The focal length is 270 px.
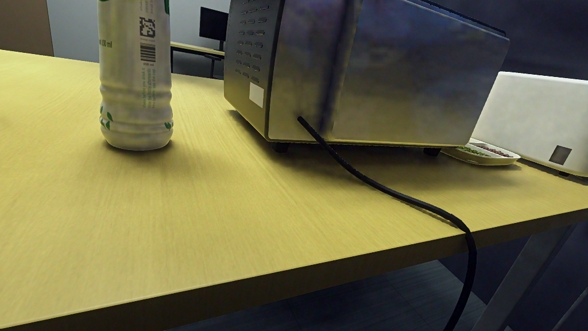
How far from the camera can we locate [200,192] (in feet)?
0.698

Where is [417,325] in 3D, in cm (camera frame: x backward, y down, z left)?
(-104.1, 61.9, -47.7)

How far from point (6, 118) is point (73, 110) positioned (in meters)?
0.066

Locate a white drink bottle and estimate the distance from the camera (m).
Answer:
[138, 59], 0.229 m

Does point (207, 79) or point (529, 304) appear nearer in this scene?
point (207, 79)

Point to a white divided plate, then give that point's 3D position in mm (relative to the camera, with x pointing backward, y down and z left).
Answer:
(498,161), at (-459, -7, -348)

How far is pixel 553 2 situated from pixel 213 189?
4.784 feet

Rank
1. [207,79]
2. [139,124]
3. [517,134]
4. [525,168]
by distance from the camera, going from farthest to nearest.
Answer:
[207,79] > [517,134] > [525,168] > [139,124]

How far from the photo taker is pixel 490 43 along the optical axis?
1.154 feet

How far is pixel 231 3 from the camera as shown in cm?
41.7

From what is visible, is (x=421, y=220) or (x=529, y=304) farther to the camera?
(x=529, y=304)

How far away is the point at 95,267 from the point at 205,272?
5.2 cm

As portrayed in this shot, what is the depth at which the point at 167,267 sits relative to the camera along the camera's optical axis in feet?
0.458

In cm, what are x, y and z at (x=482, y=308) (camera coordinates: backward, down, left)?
(-119.0, 63.2, -83.5)

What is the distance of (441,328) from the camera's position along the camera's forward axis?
41.23 inches

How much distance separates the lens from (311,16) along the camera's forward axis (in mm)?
263

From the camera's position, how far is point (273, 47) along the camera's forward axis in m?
0.261

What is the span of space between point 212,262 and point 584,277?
1.287m

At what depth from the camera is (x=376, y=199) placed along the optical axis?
26.2 centimetres
